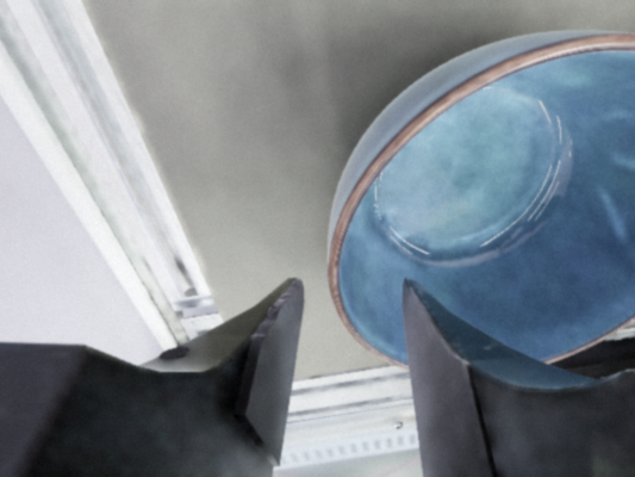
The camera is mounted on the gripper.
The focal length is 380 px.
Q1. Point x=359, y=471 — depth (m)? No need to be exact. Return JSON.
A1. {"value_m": 0.37}

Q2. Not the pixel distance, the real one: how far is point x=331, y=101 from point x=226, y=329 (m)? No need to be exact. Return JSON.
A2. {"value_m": 0.11}

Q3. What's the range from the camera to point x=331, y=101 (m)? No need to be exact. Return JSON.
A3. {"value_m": 0.16}

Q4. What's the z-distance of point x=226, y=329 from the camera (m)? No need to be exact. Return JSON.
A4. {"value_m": 0.09}

